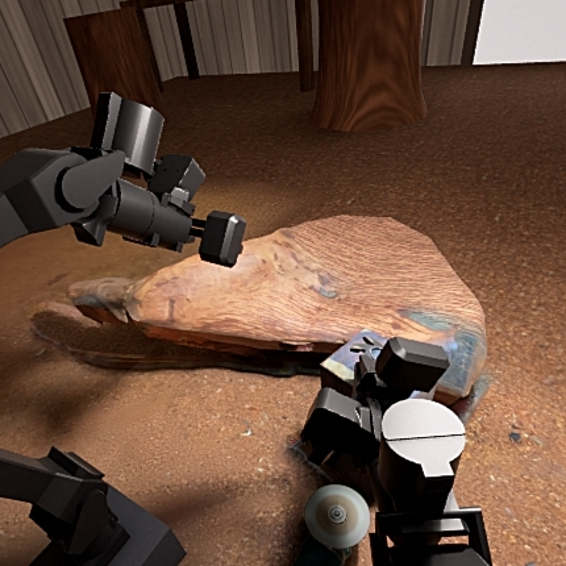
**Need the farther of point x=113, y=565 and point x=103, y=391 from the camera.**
point x=103, y=391

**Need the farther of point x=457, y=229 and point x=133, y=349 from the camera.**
point x=457, y=229

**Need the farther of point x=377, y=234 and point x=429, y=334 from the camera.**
point x=377, y=234

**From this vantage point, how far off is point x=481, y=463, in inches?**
26.2

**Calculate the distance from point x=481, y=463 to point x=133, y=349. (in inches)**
31.5

